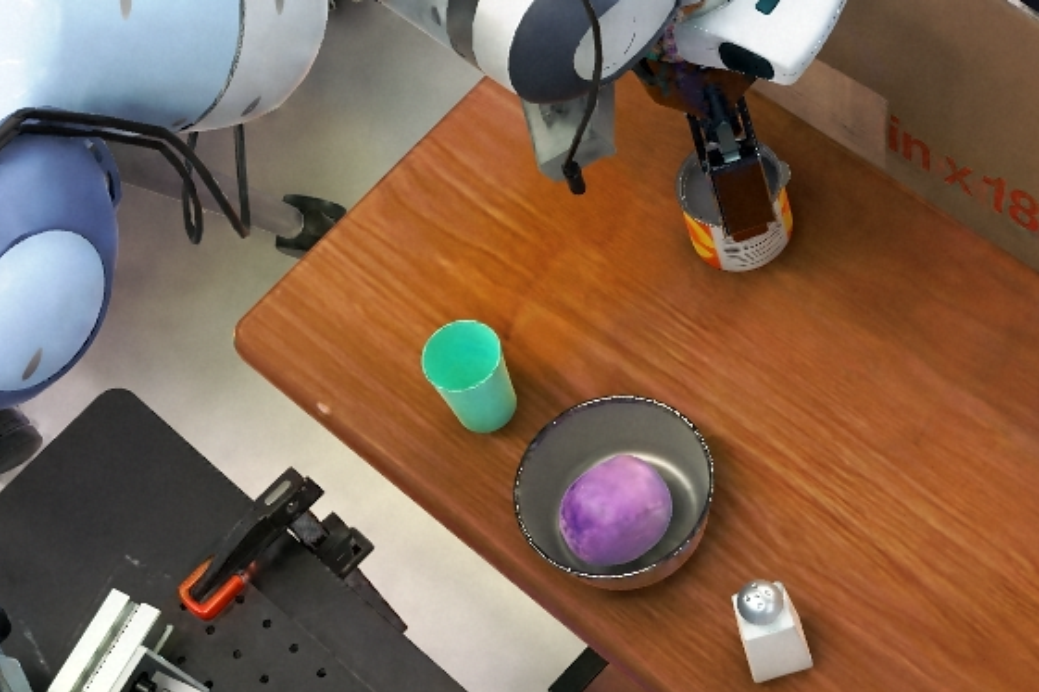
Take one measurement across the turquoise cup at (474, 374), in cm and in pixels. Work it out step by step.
True size ≈ 4.4 cm
Edges: (444, 398), (501, 353)
Apparent size = √((501 − 444)² + (398 − 353)²) = 73 px
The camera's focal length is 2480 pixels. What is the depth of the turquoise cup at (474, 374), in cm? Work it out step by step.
Depth = focal length × true size / apparent size = 2480 × 4.4 / 73 = 149.5 cm
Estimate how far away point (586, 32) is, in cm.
120.6
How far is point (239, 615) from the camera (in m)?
1.52
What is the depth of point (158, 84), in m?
1.01
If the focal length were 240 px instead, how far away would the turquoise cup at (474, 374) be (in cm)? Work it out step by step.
Depth = focal length × true size / apparent size = 240 × 4.4 / 73 = 14.5 cm
